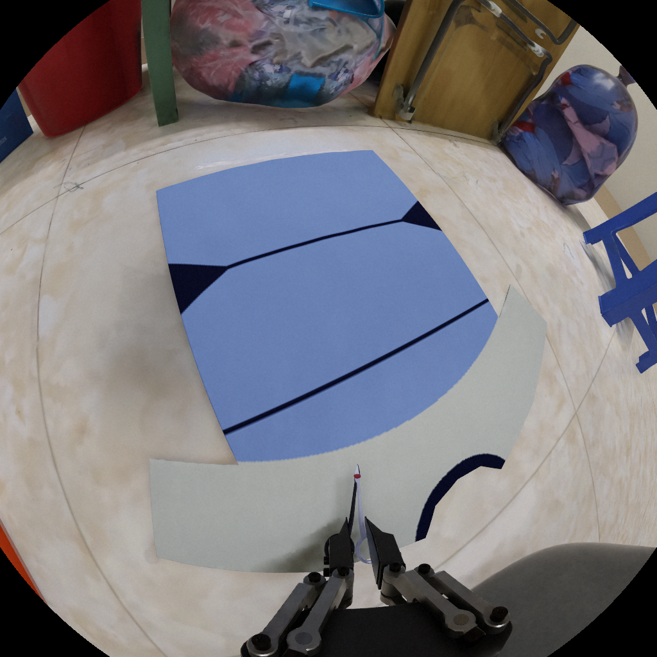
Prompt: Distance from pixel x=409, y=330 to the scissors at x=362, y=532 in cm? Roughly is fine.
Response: 18 cm.

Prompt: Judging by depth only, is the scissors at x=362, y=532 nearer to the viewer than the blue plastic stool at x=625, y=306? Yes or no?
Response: Yes.

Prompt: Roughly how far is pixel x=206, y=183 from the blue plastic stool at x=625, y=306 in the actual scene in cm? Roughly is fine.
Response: 81 cm.

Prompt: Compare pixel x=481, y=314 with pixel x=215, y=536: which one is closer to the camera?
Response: Pixel x=215, y=536.

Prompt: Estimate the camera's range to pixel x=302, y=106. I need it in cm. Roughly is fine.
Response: 38 cm.

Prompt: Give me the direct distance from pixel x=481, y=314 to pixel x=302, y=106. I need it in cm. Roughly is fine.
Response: 46 cm.

